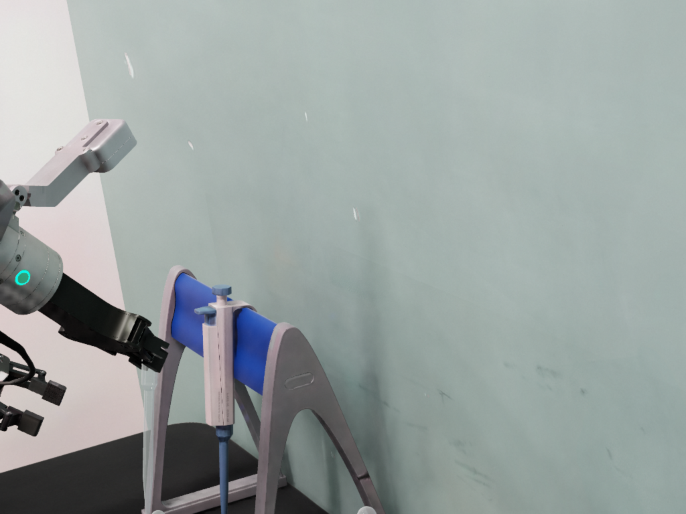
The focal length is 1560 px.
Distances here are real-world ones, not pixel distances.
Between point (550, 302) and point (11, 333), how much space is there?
1.23 meters

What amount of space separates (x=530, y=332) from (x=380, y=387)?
31.7 cm

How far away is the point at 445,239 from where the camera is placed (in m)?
1.29

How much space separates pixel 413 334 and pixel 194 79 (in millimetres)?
506

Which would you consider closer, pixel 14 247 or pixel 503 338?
pixel 14 247

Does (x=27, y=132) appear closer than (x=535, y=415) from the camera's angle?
No

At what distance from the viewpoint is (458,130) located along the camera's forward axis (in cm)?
121.9

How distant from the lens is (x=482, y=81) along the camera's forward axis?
1167 mm

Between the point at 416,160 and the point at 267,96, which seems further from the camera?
the point at 267,96

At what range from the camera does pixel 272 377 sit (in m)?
1.42

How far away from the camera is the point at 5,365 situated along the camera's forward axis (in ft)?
4.80

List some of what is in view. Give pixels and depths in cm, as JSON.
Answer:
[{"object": "translucent tube", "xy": [152, 377], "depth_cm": 130.2}]

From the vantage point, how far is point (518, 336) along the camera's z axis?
3.974 feet

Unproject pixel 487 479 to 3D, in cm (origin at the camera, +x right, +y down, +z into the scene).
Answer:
(12.2, 18.8, 132.2)

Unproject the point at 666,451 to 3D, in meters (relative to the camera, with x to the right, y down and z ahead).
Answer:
(0.220, 0.132, 1.061)

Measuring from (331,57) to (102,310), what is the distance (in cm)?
33.0

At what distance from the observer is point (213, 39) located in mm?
1664

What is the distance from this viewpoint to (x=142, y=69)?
191.4 cm
